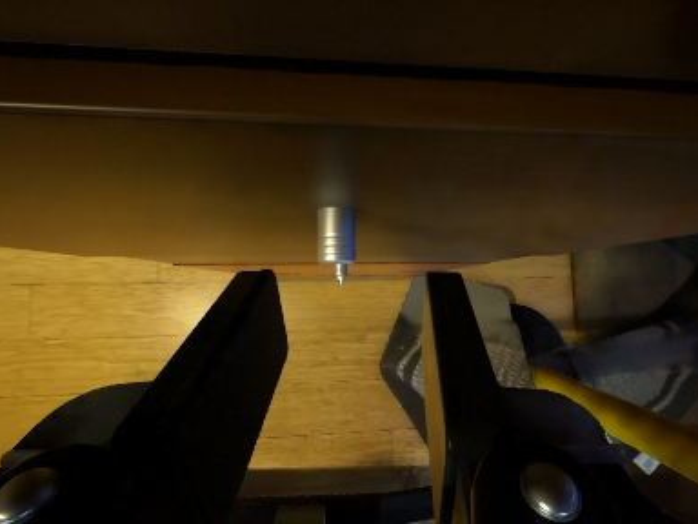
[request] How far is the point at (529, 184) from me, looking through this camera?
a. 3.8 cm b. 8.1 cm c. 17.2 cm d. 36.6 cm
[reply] b
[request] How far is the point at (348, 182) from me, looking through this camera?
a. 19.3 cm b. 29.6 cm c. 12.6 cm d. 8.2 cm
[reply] d
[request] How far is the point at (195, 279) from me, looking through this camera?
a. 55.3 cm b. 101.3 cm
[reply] b
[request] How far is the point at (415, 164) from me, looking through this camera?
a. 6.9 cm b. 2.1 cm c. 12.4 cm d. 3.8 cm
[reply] a
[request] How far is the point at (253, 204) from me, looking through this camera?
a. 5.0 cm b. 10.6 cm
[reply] b
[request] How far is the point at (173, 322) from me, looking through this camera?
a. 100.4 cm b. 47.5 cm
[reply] a
